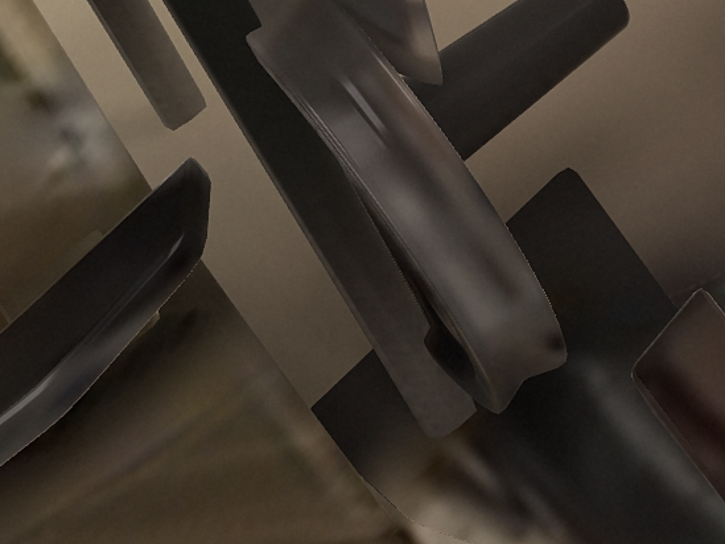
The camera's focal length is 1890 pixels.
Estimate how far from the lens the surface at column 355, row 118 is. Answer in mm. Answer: 243 mm
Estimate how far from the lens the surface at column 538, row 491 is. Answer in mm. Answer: 305 mm
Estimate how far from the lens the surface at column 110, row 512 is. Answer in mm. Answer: 270 mm
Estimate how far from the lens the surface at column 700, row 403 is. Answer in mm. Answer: 294 mm
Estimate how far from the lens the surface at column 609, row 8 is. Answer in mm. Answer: 278 mm
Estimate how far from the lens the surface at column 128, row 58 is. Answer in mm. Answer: 362 mm
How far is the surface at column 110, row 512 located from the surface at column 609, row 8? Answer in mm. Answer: 103 mm
